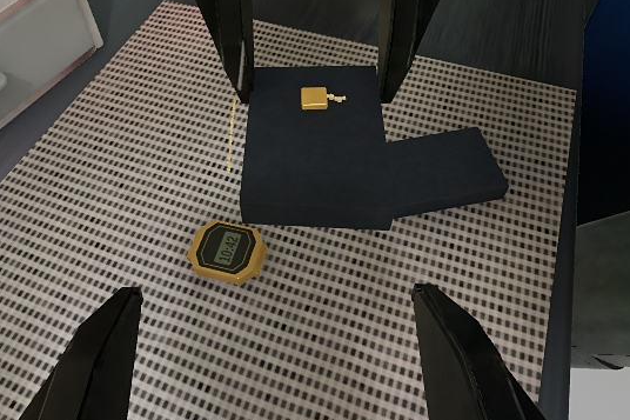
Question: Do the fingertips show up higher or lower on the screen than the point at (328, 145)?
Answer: In the picture, the fingertips appear lower than the point at (328, 145).

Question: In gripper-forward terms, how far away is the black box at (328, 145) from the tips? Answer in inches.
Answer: Roughly 2.1 in.

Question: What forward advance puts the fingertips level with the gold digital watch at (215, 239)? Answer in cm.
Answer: About 11.2 cm.

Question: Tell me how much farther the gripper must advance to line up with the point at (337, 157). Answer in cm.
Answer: Roughly 5.0 cm ahead of the tips.

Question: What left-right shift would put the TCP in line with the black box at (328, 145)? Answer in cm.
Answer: Roughly 1.5 cm to the right for the black box at (328, 145).

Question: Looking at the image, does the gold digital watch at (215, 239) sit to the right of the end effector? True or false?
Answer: false

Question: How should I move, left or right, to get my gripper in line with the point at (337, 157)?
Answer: Right for the point at (337, 157).

